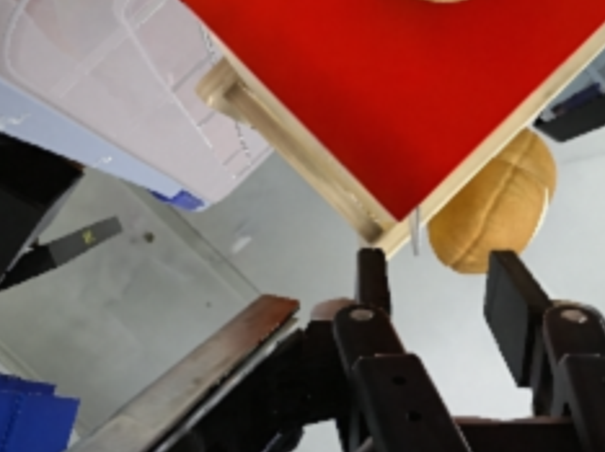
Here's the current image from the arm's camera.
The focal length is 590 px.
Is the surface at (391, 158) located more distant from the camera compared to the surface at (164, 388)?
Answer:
Yes.
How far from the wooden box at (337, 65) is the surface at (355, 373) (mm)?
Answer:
Roughly 90 mm.
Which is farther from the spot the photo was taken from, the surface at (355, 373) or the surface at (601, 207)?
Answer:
The surface at (601, 207).
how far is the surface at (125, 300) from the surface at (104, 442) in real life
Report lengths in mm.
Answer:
Roughly 1276 mm.
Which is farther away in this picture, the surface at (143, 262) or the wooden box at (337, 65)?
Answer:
The surface at (143, 262).
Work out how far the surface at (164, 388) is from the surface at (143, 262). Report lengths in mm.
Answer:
Roughly 1254 mm.
